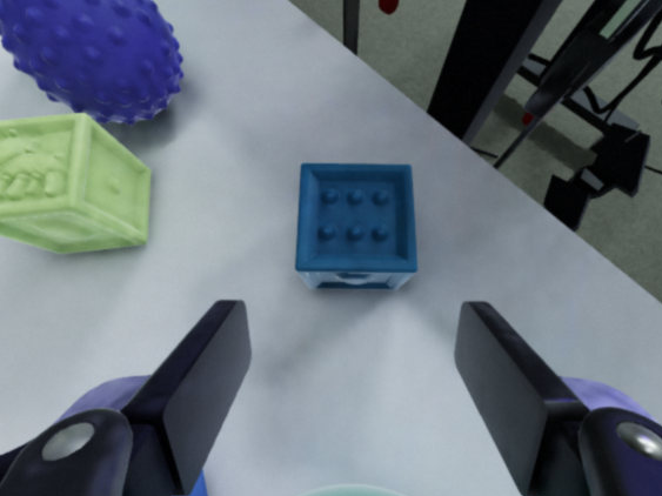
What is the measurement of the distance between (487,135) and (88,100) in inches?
40.90

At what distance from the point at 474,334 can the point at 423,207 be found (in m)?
0.133

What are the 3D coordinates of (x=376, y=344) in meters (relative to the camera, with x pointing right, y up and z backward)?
(0.027, -0.057, -0.168)

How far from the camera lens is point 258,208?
198 millimetres

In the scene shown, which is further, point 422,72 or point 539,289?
point 422,72

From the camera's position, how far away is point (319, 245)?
0.441 ft

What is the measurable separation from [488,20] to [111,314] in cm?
37.1

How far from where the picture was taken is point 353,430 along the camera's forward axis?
0.511 feet

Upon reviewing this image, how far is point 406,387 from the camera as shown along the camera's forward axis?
0.160 m

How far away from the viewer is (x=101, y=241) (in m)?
0.187

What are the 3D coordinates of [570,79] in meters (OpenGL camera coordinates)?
(0.133, 0.093, -0.155)

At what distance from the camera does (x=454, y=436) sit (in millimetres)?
152

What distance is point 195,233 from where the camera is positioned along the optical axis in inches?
7.66

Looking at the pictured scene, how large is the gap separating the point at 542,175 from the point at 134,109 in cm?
105.7

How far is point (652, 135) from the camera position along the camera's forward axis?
904 millimetres

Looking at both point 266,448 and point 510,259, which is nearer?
point 266,448

